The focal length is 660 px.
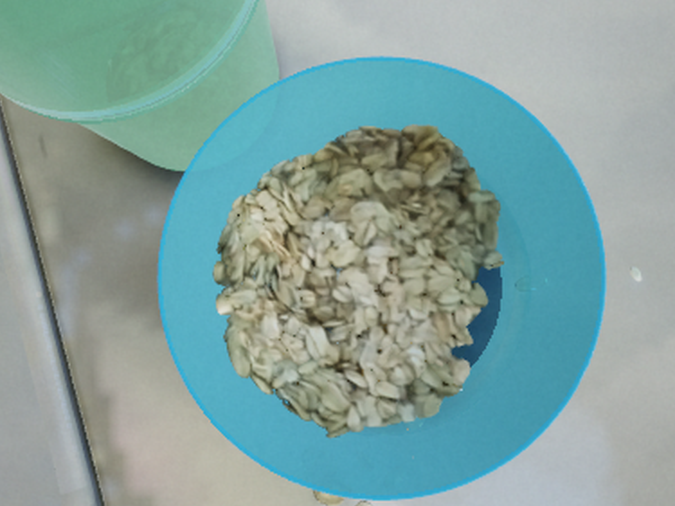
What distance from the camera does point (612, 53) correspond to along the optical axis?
0.231 m

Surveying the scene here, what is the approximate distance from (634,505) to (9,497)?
0.207 m

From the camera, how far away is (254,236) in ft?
0.683

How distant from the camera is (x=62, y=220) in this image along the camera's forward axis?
240mm

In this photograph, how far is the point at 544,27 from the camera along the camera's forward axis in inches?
9.22

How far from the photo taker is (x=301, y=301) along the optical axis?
21.4 cm

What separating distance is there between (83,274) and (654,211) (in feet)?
0.645

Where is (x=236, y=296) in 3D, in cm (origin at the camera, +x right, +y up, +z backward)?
(-3.2, -1.4, -20.8)

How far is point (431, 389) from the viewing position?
212 mm

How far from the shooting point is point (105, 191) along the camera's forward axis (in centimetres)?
23.9

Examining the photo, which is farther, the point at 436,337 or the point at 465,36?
the point at 465,36

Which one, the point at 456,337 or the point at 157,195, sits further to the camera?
the point at 157,195

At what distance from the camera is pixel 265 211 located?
0.690 feet

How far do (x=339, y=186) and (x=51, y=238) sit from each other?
0.109 m

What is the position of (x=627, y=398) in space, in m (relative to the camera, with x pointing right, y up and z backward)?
(0.091, -0.046, -0.214)

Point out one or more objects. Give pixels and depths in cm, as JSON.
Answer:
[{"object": "oats", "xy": [441, 171], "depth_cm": 21.1}]

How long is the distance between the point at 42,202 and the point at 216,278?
8.3cm
